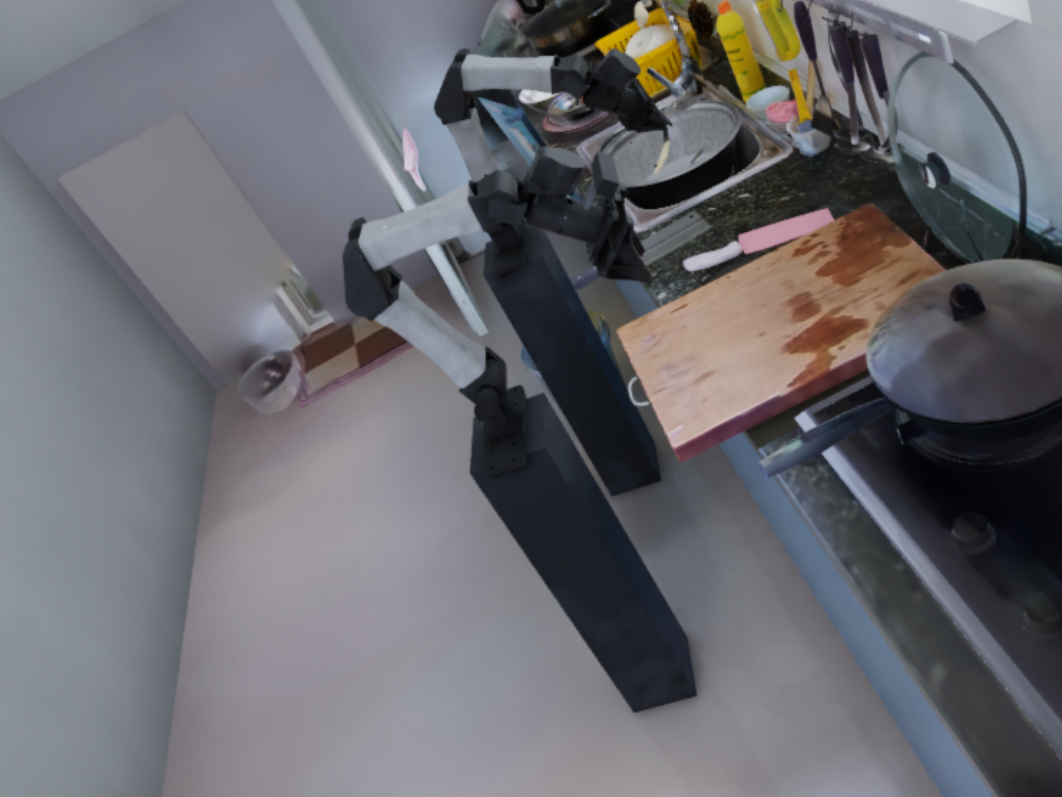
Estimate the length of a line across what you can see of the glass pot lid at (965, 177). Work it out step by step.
Physical span ≈ 32.5 cm
Opposite edges: (906, 58), (1004, 255)
Apparent span = √((1004 - 906)² + (255 - 58)²) = 220 px
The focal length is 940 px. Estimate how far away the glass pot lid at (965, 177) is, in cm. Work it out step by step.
Depth = focal length × physical span / apparent span = 940 × 32.5 / 220 = 138.9 cm
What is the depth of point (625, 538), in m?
1.858
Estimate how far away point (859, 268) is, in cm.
152.9
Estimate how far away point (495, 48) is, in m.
2.980
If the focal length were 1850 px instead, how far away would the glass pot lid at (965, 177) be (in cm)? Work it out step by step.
Depth = focal length × physical span / apparent span = 1850 × 32.5 / 220 = 273.3 cm
